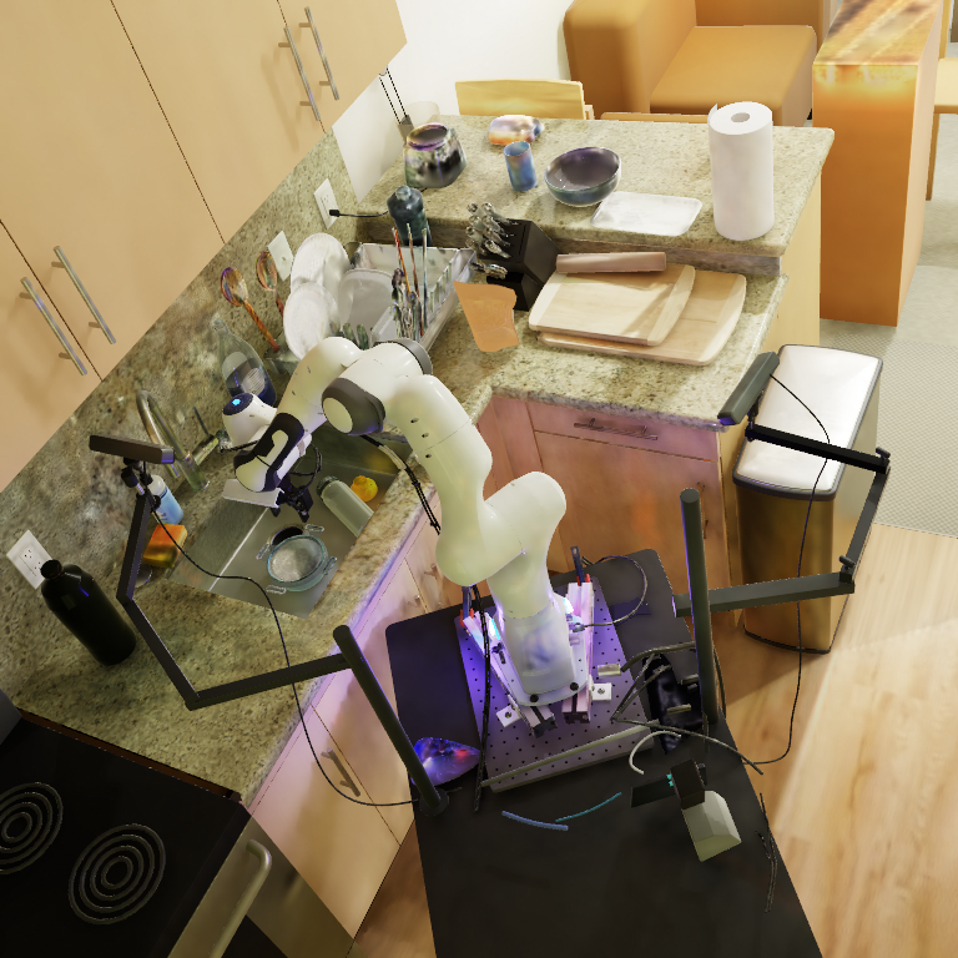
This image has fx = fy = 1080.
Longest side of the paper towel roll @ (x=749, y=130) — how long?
0.31 metres
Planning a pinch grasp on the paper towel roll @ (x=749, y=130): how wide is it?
0.14 metres
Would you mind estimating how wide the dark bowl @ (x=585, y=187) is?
0.20 metres
